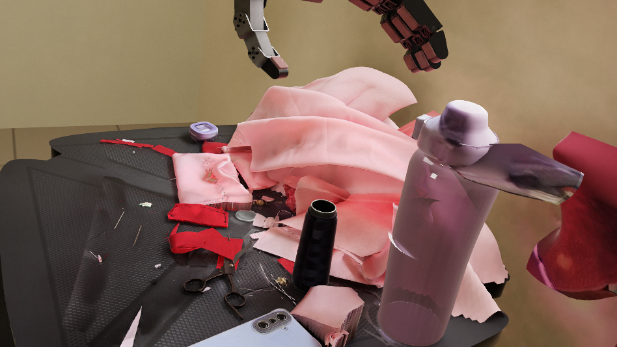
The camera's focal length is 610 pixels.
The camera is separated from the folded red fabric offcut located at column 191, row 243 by 85.4 centimetres.
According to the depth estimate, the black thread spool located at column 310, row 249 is 79.9 centimetres from the camera.
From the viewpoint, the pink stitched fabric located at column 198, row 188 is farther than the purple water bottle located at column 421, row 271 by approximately 28.7 centimetres.
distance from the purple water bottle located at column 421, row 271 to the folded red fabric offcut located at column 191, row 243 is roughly 32.5 centimetres
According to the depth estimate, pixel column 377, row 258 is 85.8 centimetres from the camera.
